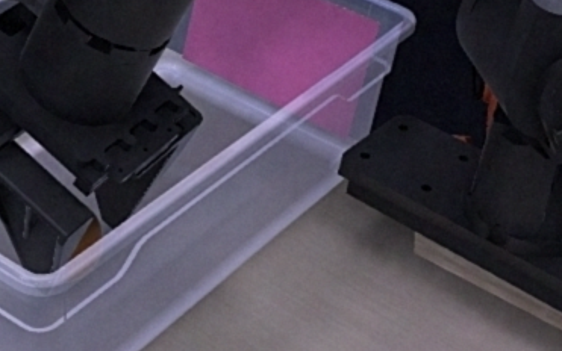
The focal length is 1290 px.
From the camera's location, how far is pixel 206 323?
662 mm

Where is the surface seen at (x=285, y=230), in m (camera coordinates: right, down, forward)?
(0.003, 0.031, 0.732)

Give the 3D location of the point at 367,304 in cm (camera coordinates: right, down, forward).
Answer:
(4.6, 6.9, 69.1)

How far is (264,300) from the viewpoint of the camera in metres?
0.682

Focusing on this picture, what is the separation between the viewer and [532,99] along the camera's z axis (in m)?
0.599

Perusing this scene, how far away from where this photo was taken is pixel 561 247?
0.662 m

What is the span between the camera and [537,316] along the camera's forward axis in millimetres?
703

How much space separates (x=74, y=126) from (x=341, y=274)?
19.5 cm

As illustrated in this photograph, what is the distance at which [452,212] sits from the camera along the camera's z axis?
68.3 cm

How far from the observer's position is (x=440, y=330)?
2.240 ft

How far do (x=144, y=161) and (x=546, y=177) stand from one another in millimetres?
198

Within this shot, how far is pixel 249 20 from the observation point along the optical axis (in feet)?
2.596

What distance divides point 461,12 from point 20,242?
0.801ft

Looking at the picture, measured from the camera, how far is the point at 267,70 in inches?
31.44

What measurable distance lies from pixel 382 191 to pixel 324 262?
0.052 m

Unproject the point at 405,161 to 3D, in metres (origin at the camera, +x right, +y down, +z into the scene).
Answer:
(0.068, -0.008, 0.715)
